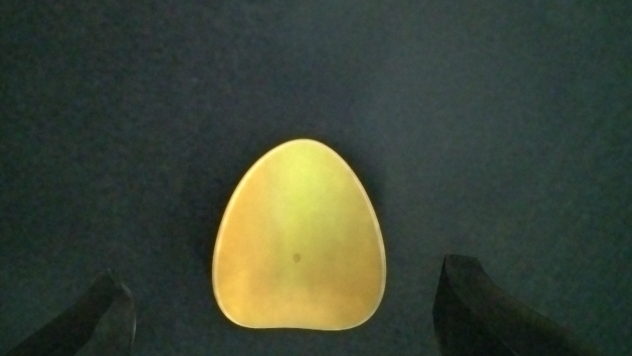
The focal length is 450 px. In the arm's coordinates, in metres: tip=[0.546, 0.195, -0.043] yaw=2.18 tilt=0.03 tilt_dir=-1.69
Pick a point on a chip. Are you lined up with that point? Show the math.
Chip: pixel (299, 220)
Going straight down, the gripper lands at: (281, 257)
Gap right in the image ≈ 0.004 m
Gap up in the image ≈ 0.009 m
Image right, in the arm's axes = (cos(yaw), sin(yaw)) = (cos(2.18), sin(2.18)) = (-0.572, 0.820)
Image up, in the arm's axes = (-sin(yaw), cos(yaw)) = (-0.820, -0.572)
Move = gap right × image right + gap up × image up = 0.004 × (-0.572, 0.820) + 0.009 × (-0.820, -0.572) = (-0.010, -0.002) m
Goal = tip + move = (0.546, 0.195) + (-0.010, -0.002) = (0.536, 0.193) m
Distance to move = √((-0.010)² + (-0.002)²) = 0.010 m
Lined up (within 0.02 m)? 0.010 < 0.02, so yes
